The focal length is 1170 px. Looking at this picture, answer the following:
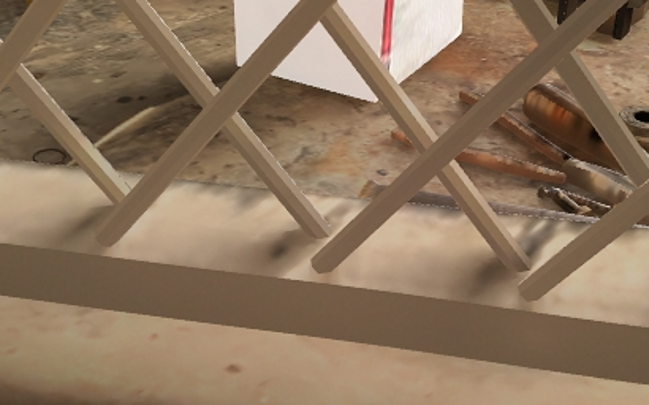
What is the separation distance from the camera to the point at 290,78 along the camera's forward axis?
3.191 ft

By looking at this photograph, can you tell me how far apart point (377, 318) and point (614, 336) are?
0.11 metres

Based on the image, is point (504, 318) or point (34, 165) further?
point (34, 165)

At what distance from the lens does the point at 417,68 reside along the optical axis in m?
1.00

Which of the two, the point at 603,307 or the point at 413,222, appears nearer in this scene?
the point at 603,307

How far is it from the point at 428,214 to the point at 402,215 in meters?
0.01

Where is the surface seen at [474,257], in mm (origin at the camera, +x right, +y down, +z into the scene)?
(72, 26, 565)

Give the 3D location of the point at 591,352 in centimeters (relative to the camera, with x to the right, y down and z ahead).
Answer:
(12.5, 7.0, 54.9)

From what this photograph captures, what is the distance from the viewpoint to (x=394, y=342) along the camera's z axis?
0.57m

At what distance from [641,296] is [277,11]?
1.596 ft

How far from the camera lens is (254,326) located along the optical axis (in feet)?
1.90

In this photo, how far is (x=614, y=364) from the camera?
1.805 ft

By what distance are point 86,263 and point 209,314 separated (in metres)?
0.07

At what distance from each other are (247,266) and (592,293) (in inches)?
6.46

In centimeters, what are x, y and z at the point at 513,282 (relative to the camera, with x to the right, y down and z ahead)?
(8.9, 3.8, 55.4)

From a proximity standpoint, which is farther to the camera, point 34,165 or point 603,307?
point 34,165

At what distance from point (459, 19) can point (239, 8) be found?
0.21 metres

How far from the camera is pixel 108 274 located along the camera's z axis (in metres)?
0.58

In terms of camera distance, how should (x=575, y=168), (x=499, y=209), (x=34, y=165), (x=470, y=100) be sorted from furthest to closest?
(x=470, y=100)
(x=575, y=168)
(x=499, y=209)
(x=34, y=165)

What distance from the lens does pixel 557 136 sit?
886mm

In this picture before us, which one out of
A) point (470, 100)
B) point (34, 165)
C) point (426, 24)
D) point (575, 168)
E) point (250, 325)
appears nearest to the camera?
point (250, 325)

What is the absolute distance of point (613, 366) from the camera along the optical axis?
0.55 metres

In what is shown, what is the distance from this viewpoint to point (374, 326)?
0.56 m
